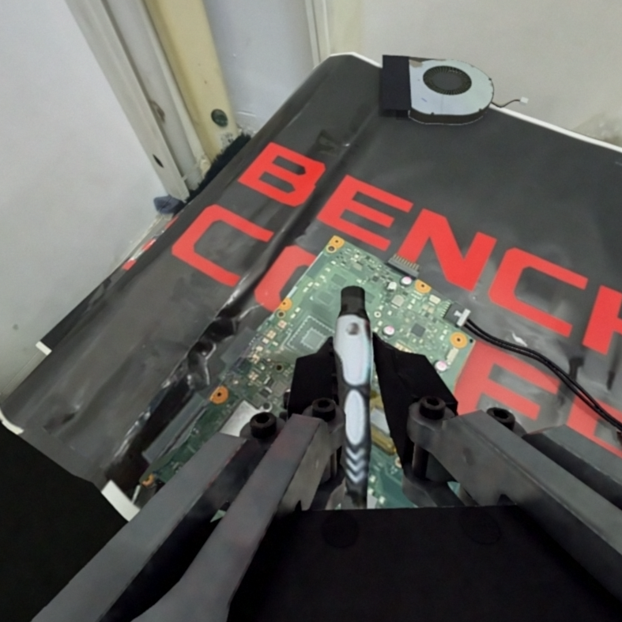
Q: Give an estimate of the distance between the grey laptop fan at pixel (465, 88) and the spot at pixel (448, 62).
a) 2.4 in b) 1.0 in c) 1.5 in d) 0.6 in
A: c) 1.5 in
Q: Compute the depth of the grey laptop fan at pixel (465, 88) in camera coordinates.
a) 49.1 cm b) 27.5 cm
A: b) 27.5 cm
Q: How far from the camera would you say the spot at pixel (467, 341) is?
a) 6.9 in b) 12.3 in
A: a) 6.9 in
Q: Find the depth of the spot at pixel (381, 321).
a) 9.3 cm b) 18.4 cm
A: b) 18.4 cm
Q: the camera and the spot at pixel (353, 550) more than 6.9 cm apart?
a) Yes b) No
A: b) No
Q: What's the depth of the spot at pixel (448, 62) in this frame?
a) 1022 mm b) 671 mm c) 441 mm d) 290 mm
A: d) 290 mm
